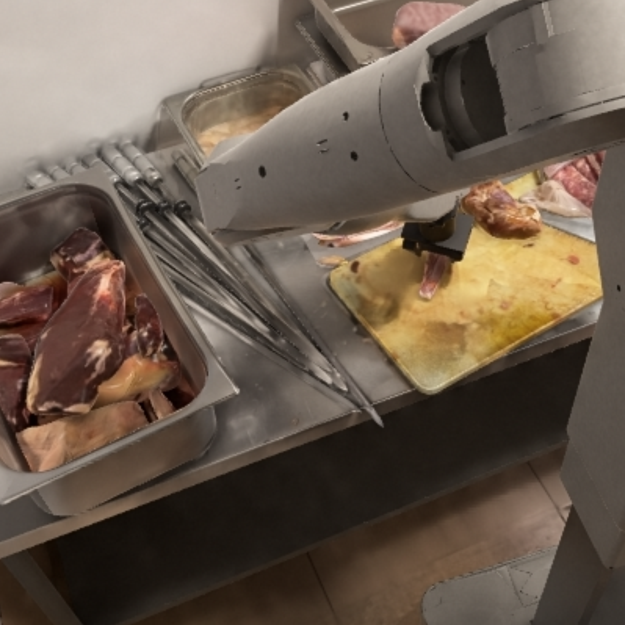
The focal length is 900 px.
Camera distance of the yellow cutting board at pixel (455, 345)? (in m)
1.40 m
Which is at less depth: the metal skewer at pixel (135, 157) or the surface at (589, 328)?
the surface at (589, 328)
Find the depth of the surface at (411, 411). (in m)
2.02 m
